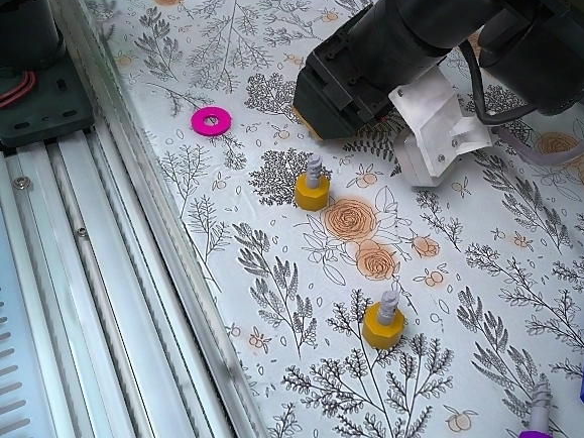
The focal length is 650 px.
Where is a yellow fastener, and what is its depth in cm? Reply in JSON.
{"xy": [316, 183], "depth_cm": 46.1}
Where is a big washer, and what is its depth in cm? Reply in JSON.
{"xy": [199, 118], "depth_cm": 52.4}
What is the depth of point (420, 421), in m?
0.378
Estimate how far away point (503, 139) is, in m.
0.445
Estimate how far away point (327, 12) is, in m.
0.641
